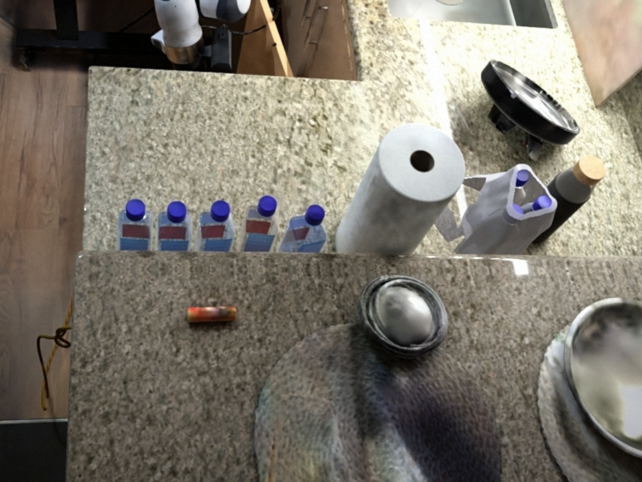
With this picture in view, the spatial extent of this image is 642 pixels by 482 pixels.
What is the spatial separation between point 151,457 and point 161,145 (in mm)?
620

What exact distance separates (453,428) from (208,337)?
403 millimetres

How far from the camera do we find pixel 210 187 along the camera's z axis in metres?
1.43

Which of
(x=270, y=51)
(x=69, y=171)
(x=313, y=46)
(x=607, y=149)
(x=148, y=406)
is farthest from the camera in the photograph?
(x=69, y=171)

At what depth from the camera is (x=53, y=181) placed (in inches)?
90.62

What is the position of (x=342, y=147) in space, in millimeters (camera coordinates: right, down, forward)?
(43, -188, 1536)

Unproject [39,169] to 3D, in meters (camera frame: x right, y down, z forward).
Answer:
(-0.870, -0.222, 2.310)

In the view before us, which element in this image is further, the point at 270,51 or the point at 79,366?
the point at 270,51

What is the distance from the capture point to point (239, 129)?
1500mm

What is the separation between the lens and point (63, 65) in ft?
8.22

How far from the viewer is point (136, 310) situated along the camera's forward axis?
116.0cm

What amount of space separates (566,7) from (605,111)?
298 mm

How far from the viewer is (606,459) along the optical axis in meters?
1.22

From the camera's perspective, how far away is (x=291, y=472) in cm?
109.7

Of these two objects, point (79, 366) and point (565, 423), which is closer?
point (79, 366)

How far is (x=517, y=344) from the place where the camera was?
1284 millimetres

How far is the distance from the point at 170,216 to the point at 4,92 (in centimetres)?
151.6
